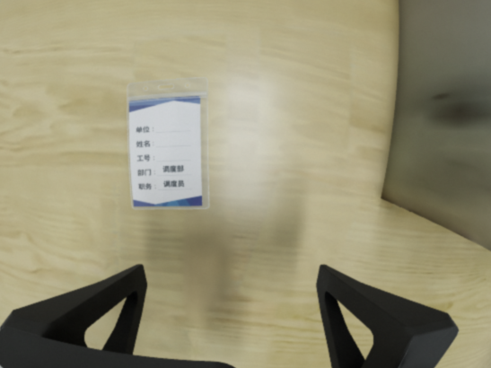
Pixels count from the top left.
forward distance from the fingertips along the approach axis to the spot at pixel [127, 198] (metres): 0.123
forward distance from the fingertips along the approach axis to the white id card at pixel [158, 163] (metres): 0.127
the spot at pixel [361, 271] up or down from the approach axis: down
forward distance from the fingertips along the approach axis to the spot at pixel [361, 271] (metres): 0.111
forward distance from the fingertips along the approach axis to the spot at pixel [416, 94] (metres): 0.106
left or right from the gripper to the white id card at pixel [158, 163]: left
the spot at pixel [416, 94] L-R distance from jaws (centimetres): right: 15.8
